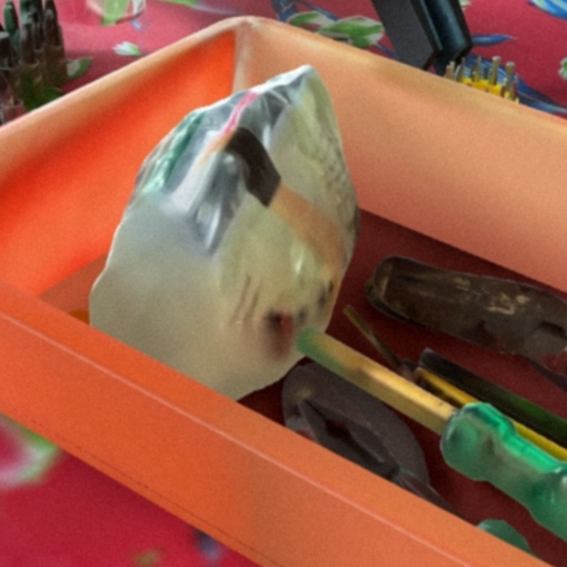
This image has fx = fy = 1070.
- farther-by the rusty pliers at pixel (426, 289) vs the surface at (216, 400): 12 cm
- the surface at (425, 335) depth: 39 cm
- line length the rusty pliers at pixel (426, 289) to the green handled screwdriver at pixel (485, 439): 8 cm
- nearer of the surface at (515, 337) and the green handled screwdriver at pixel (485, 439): the green handled screwdriver at pixel (485, 439)
